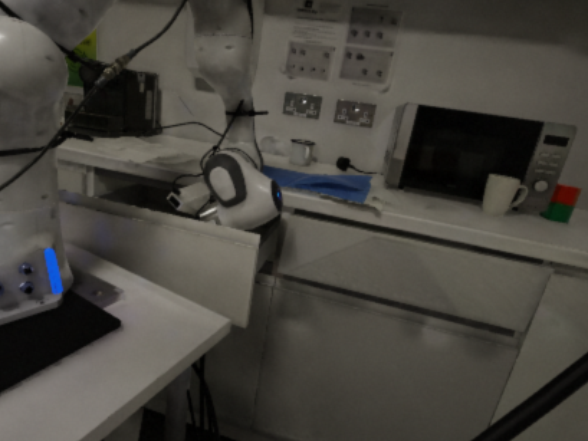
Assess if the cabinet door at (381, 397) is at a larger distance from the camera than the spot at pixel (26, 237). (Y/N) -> Y
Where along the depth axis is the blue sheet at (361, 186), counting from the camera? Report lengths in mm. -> About 953 millimetres
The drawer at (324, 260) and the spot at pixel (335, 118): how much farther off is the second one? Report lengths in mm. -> About 438 millimetres
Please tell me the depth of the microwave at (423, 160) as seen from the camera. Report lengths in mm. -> About 1023 millimetres
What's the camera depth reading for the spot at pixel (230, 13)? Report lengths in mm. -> About 586 millimetres
